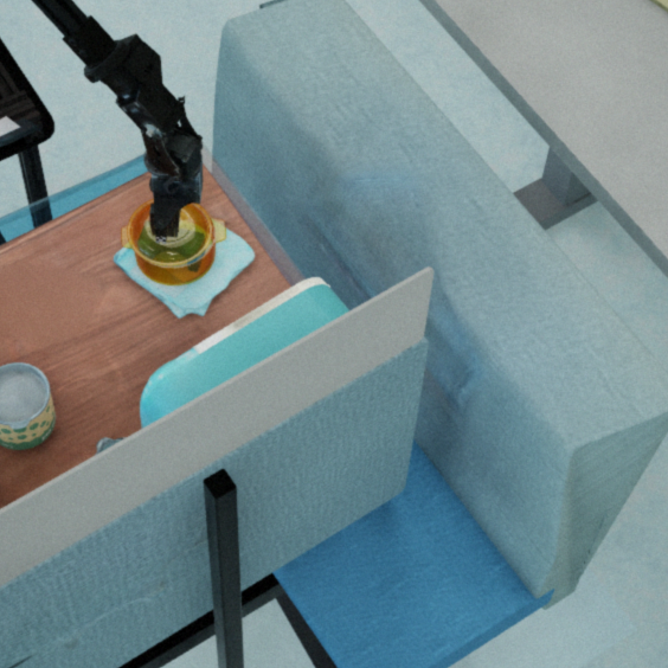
Query: How far is the orange pot near <166, 275> to pixel <296, 315>? I need it in feet.
Result: ~0.7 ft
Query: How far does pixel <151, 204> lie from the point of view of this shot? I need it in feet.
Result: Close to 5.3 ft.
Query: How far is it from pixel <151, 204> over to the light blue cloth near <231, 257>? I need it in feet.
Result: Roughly 0.4 ft.
Query: How far off is pixel <134, 94> from pixel <389, 648>? I need it in feet.
Result: About 2.1 ft.
Query: From the camera, how far is the orange pot near <166, 275>? I need it in feet.
Result: It's 5.4 ft away.
Query: Estimate the distance between the camera and the light blue cloth near <231, 257>. I need it in feet.
Result: 5.6 ft from the camera.
Query: Which object lies further away from the lens, pixel <492, 345> or pixel <473, 2>?
Result: Pixel <473, 2> is further.
Query: From where this photo was taken, how far away is pixel <134, 94>? I need it in feet.
Result: About 4.9 ft.
